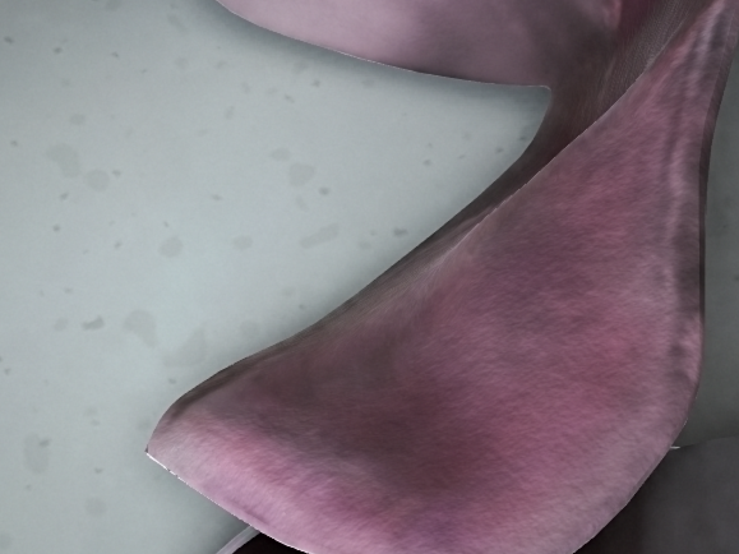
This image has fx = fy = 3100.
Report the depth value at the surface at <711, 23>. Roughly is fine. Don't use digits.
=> fifty-five centimetres
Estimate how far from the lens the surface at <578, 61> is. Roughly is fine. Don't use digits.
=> sixty-three centimetres
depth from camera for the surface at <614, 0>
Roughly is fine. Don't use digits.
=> sixty-one centimetres
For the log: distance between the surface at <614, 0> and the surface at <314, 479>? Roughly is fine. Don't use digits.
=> thirteen centimetres
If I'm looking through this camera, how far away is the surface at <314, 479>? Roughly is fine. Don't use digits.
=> fifty-five centimetres
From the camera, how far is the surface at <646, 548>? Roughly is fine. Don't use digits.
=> fifty-five centimetres
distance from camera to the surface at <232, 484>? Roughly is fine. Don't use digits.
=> fifty-six centimetres
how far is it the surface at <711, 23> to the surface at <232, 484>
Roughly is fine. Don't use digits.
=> twelve centimetres
